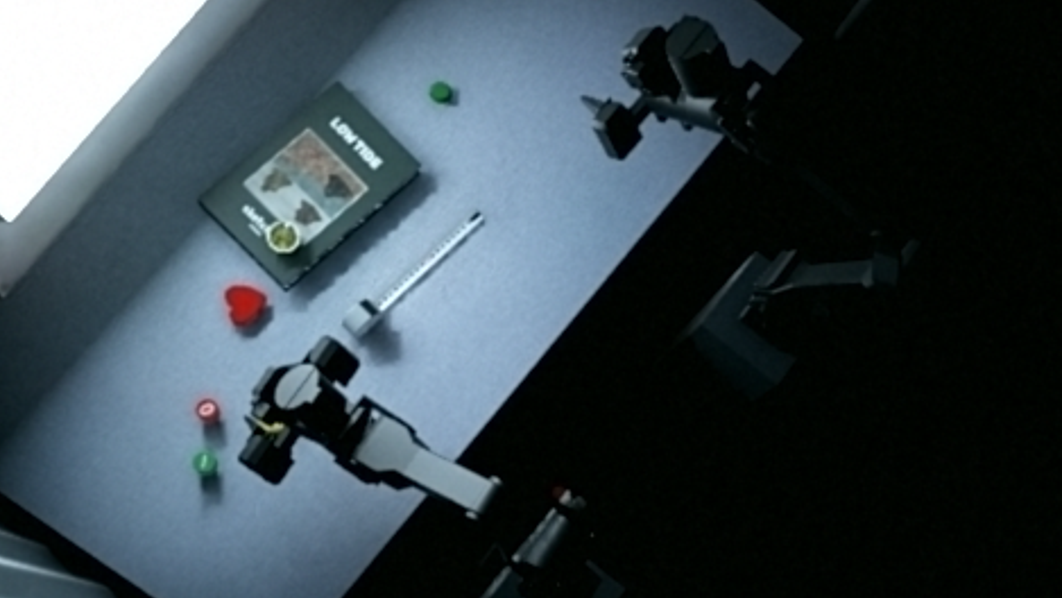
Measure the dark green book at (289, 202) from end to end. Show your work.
Actual size ~ 25.2 cm
Edge pixels: (240, 246), (380, 123)
Size in pixels = sqrt((380 - 240)**2 + (246 - 123)**2) = 186 px
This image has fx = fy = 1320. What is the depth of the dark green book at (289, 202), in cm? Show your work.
Distance = focal length * actual size / size in pixels = 1320 * 25.2 / 186 = 178.8 cm
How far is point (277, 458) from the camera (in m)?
1.57
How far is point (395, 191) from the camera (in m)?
1.80
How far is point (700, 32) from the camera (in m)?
1.40
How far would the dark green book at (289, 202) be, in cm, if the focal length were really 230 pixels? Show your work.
Distance = focal length * actual size / size in pixels = 230 * 25.2 / 186 = 31.2 cm
